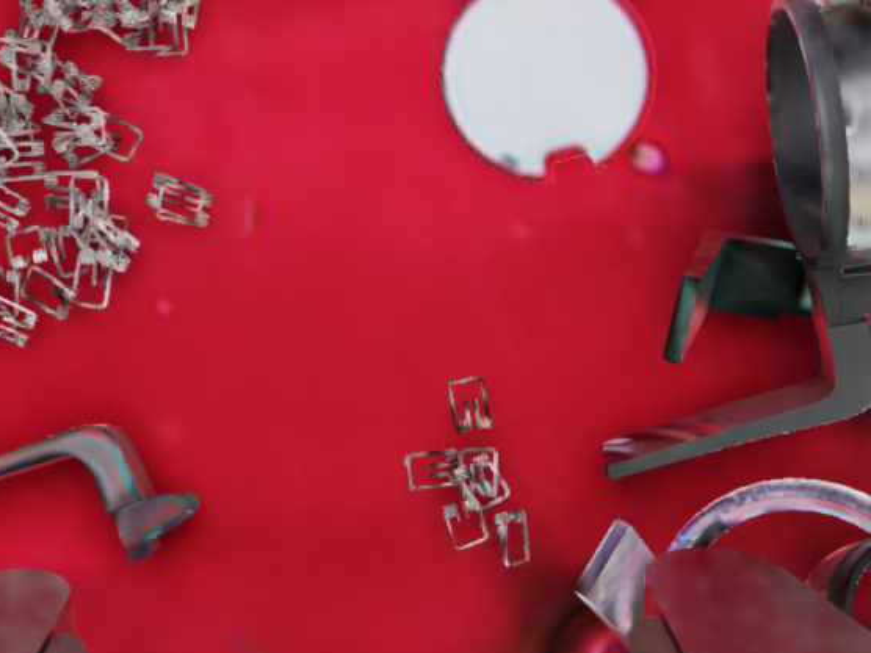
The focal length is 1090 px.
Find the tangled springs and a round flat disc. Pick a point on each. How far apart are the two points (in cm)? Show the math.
Tangled springs: pixel (61, 140), depth ≈ 29.9 cm
Round flat disc: pixel (520, 85), depth ≈ 30.7 cm
Offset in the image plane ≈ 12.8 cm
Depth offset = 30.7 - 29.9 = 0.8 cm
Straight-line distance = √(offset in the image plane² + depth offset²) = √(12.8² + 0.8²) = 12.8 cm
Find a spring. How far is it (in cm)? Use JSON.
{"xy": [455, 458], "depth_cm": 30.0}
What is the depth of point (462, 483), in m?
0.30
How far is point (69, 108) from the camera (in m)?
0.30
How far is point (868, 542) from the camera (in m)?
0.28
